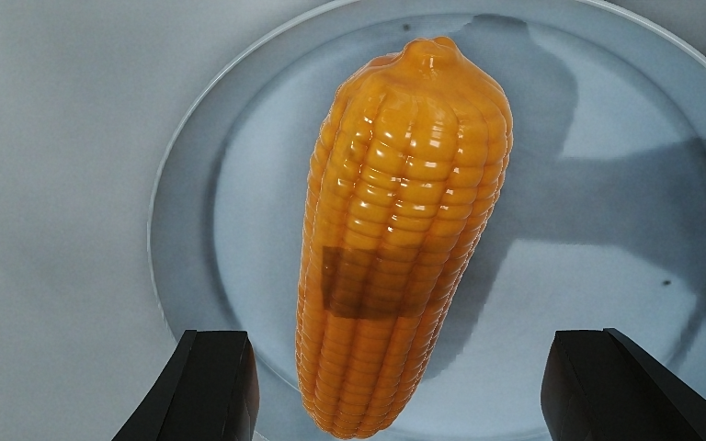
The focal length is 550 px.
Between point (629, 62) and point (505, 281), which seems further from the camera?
point (505, 281)

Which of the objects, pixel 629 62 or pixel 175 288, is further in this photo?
pixel 175 288

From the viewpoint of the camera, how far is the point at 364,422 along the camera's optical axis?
0.163 m

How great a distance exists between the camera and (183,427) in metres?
0.087

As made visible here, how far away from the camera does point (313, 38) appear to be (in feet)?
0.453

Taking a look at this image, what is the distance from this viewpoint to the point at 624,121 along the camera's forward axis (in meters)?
0.144

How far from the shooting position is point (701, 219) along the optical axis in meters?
0.154

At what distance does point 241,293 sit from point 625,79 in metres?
0.136

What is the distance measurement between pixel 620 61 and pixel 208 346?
0.385ft

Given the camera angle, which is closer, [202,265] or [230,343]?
[230,343]

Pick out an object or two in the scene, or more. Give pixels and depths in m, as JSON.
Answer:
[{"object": "orange corn", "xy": [370, 321], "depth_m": 0.139}]

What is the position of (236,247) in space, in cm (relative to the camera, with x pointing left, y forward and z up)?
(3.9, 18.4, -0.9)

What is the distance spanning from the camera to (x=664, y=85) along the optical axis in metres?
0.135

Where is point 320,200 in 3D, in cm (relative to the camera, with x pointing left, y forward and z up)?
(0.8, 12.7, 0.5)

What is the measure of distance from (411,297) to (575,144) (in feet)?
0.203

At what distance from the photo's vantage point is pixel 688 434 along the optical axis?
8.0 centimetres

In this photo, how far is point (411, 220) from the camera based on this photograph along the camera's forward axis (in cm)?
11.9

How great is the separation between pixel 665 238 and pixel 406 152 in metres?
0.094
